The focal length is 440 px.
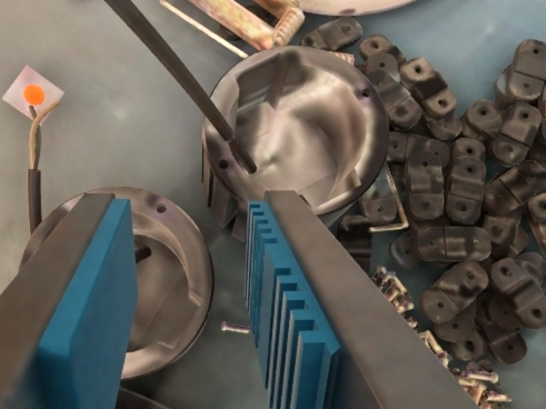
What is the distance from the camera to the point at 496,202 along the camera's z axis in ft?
0.532

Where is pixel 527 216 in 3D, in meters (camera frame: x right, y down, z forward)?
(0.083, 0.007, 0.168)

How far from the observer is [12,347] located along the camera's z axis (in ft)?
0.110

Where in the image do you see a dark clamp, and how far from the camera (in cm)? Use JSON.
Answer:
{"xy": [450, 301], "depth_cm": 14.8}

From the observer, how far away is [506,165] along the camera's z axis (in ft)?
0.554

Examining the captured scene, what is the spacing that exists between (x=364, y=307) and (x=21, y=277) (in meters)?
0.038

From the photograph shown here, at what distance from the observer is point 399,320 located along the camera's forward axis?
0.143 feet

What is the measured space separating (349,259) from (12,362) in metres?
0.040

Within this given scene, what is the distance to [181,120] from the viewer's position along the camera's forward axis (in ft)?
0.533

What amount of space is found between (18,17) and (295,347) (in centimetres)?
17.9

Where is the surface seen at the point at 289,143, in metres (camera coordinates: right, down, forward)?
(0.003, -0.018, 0.149)

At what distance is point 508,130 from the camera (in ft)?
0.560

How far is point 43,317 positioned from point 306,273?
0.099ft

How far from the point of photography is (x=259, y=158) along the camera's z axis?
0.479 ft

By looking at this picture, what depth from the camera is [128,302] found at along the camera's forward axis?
0.234 feet
